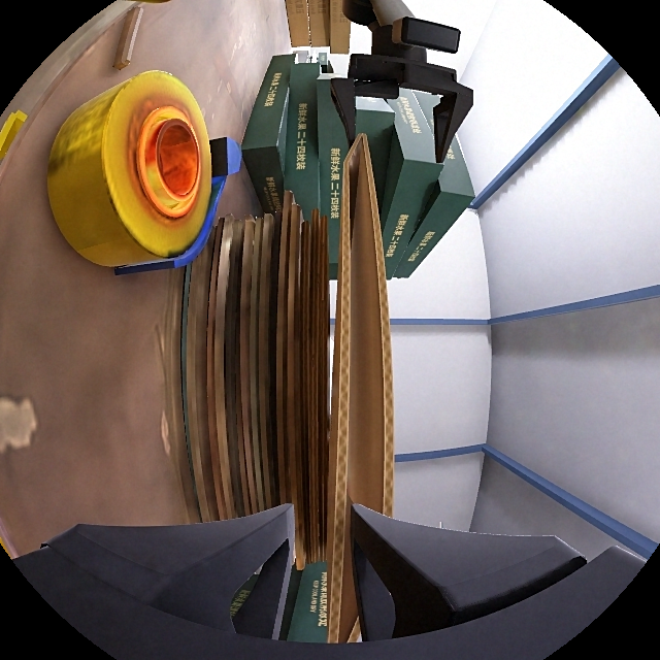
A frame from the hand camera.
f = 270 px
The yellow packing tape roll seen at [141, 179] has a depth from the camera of 104 mm.
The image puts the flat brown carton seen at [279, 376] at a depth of 221 mm.
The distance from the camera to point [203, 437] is 235 mm.
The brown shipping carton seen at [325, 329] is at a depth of 250 mm.
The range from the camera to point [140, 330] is 183 mm.
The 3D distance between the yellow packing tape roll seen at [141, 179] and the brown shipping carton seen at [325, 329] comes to 192 mm.
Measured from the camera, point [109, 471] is 126 mm away.
